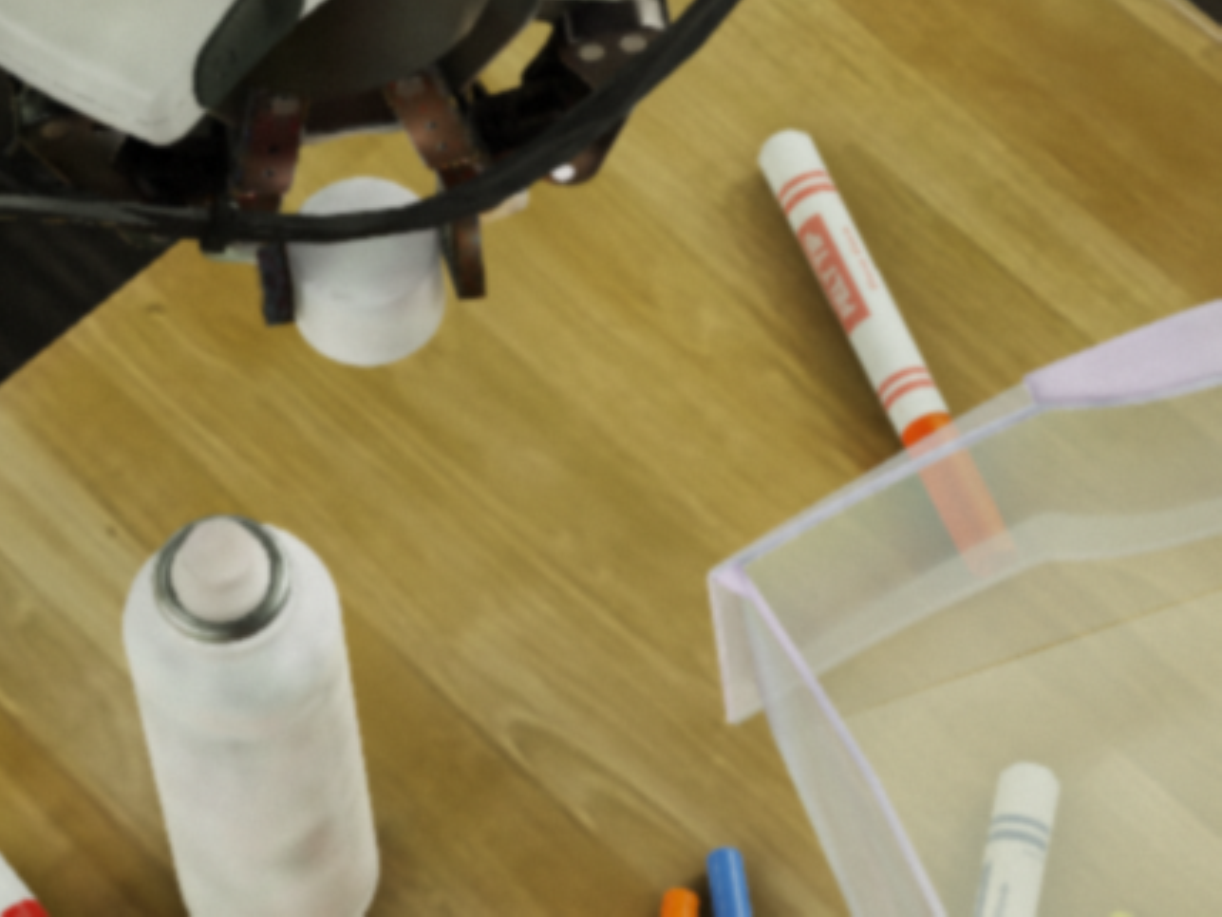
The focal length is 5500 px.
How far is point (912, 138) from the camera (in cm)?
146.0
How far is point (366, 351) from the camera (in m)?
1.213
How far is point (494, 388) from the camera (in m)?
1.428
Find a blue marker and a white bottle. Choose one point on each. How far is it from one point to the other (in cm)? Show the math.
Blue marker: at (724, 895), depth ≈ 134.1 cm
White bottle: at (195, 622), depth ≈ 121.8 cm
Gap across the image ≈ 14.2 cm
Depth gap = 134.1 - 121.8 = 12.3 cm
Total distance = √(gap across the image² + depth gap²) = √(14.2² + 12.3²) = 18.8 cm
